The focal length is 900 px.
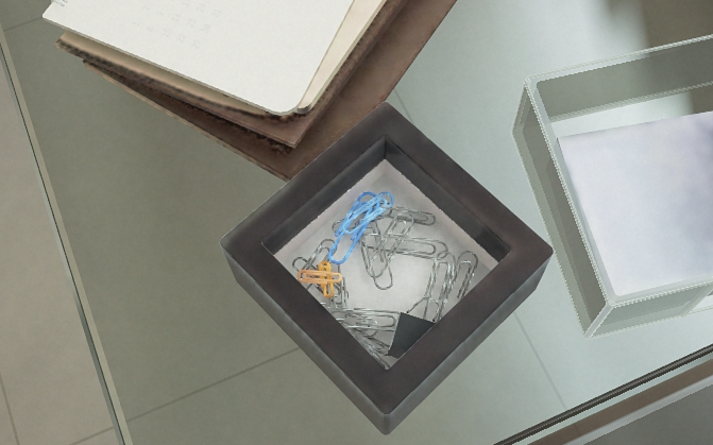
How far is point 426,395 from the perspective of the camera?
0.313 meters

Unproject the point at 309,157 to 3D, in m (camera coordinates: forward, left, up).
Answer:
(0.352, 0.018, 0.025)

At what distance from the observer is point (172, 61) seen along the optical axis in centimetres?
32.9

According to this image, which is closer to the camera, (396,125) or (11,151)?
(396,125)

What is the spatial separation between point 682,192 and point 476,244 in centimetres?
7.5

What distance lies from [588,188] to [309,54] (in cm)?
10.9

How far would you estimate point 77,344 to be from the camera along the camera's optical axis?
3.627ft

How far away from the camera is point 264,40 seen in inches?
12.82

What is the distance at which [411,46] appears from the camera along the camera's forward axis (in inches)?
14.60

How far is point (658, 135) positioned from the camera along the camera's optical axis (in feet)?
1.065

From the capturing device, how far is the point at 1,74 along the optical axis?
1.261 meters

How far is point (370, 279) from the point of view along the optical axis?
1.070ft

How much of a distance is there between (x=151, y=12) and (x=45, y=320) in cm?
86.0

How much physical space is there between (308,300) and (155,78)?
110mm

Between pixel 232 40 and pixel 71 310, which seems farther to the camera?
pixel 71 310

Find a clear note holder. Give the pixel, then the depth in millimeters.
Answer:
[587, 99], 345 millimeters

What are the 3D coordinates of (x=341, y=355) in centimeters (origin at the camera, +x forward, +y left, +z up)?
(28.5, 0.5, -4.2)

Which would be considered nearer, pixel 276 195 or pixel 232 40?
pixel 276 195
